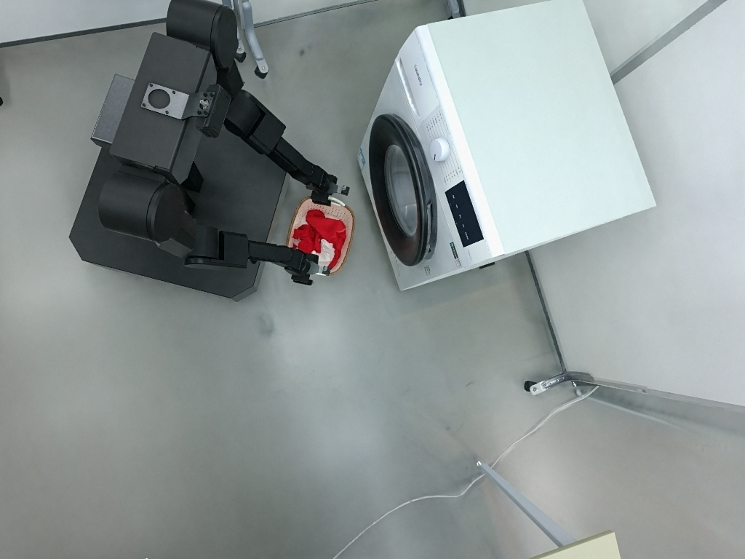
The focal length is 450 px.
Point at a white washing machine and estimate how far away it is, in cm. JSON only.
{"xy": [466, 166], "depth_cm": 107.2}
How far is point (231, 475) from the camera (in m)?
1.68
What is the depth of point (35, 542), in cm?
153.9
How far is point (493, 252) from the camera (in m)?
1.06
